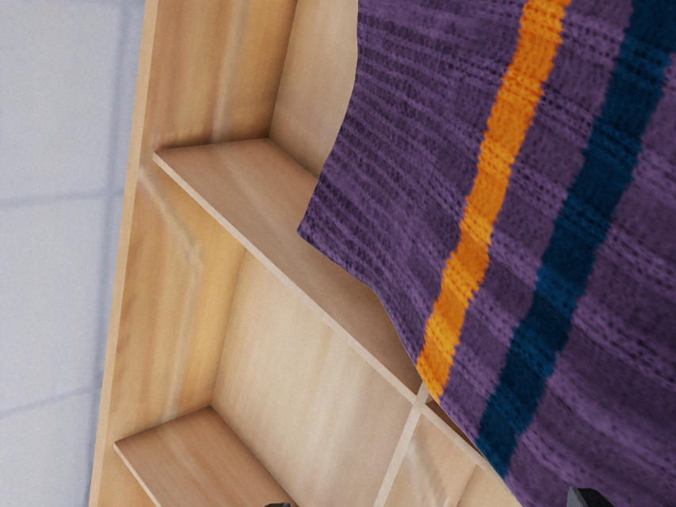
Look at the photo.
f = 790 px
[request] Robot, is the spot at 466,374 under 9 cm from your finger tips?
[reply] Yes.
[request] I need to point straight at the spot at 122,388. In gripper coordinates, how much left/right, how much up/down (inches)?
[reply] Left by 3.7 in / down by 2.9 in.
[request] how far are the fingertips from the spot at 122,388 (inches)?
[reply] Roughly 7.2 in.
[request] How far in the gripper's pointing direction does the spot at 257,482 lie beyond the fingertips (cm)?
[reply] Roughly 13.7 cm.
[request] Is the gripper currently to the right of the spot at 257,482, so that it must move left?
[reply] Yes.
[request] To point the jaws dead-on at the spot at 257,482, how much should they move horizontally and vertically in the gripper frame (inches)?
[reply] Left by 2.1 in / down by 4.3 in.
